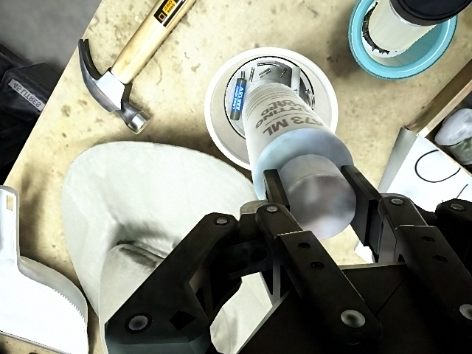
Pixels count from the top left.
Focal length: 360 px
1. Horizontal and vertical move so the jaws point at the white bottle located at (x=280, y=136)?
Lining up the fingers on the white bottle located at (x=280, y=136) means moving them 13 mm to the left and 23 mm up.
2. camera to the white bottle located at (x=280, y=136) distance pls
The z-distance from the camera to the white bottle located at (x=280, y=136) is 172 mm.
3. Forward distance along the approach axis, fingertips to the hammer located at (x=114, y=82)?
Ignoring sideways offset, the hammer is ahead of the fingertips along the gripper's axis by 229 mm.
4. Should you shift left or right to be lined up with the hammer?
With respect to the fingers, the hammer is located on the left.
